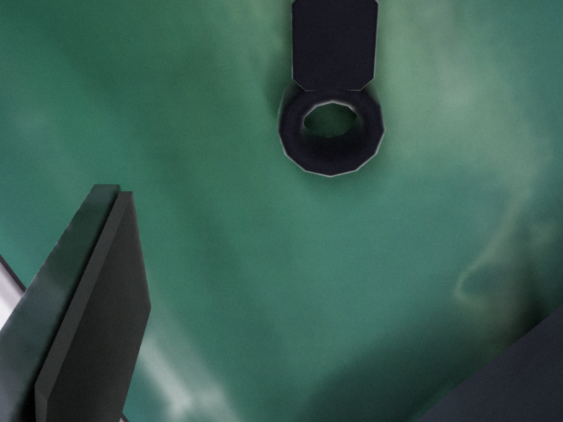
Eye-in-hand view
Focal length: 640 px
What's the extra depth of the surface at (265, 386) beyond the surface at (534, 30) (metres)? 0.067 metres
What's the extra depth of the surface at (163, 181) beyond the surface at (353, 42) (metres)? 0.038 metres
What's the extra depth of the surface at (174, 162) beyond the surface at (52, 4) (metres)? 0.022 metres
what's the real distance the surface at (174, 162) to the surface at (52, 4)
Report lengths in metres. 0.048 metres
